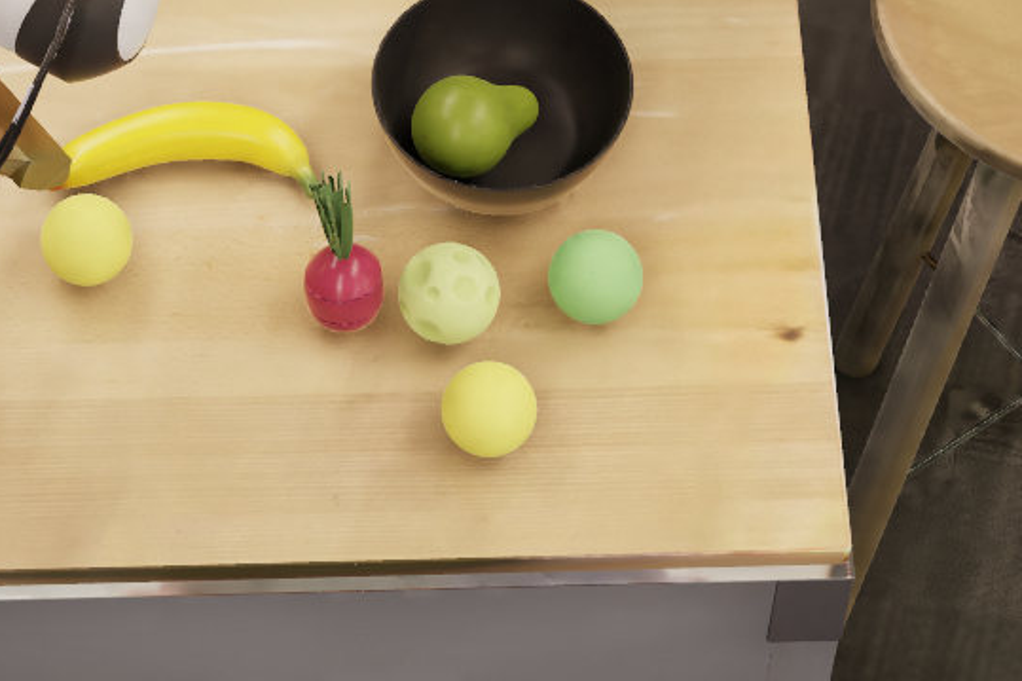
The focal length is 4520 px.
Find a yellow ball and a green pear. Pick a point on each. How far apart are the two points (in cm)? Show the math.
Yellow ball: at (488, 414), depth ≈ 281.6 cm
Green pear: at (461, 128), depth ≈ 292.0 cm
Difference in the image plane ≈ 18.1 cm
Depth difference = 292.0 - 281.6 = 10.4 cm
Straight-line distance = √(difference in the image plane² + depth difference²) = √(18.1² + 10.4²) = 20.9 cm
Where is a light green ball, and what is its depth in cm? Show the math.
Pixel: (442, 277)
Opposite edges: (398, 294), (500, 294)
Size in the image = 500 - 398 = 102 px
True size ≈ 6.5 cm
Distance from the camera = focal length × true size / size in the image = 4520 × 6.5 / 102 = 288.0 cm
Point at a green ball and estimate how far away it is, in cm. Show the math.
Pixel: (600, 262)
Opposite edges: (547, 276), (642, 276)
Size in the image = 642 - 547 = 95 px
True size ≈ 6.0 cm
Distance from the camera = focal length × true size / size in the image = 4520 × 6.0 / 95 = 285.5 cm
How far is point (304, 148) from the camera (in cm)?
296.0
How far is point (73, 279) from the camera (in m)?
2.896
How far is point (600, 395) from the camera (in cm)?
288.8
